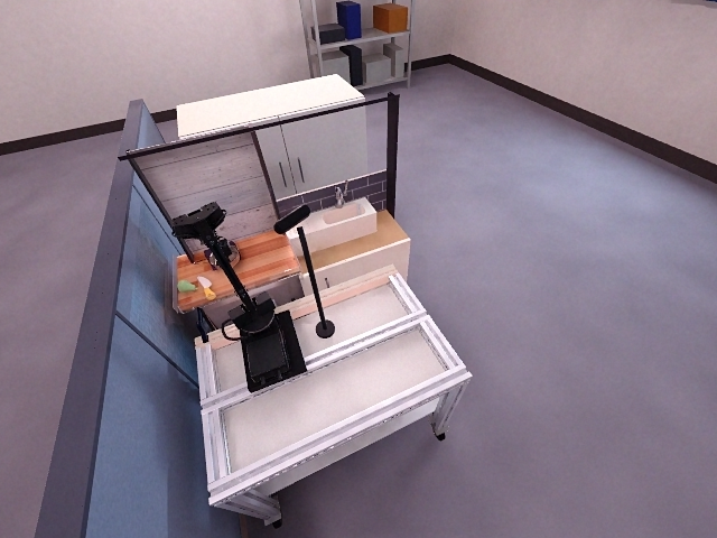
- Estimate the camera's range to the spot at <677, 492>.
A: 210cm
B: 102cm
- B
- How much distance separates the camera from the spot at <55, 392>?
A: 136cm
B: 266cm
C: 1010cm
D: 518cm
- A
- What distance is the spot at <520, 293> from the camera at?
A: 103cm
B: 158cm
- B
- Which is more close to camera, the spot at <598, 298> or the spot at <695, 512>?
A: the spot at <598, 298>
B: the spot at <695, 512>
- B
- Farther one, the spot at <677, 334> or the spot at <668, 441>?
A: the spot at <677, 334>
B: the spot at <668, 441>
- A
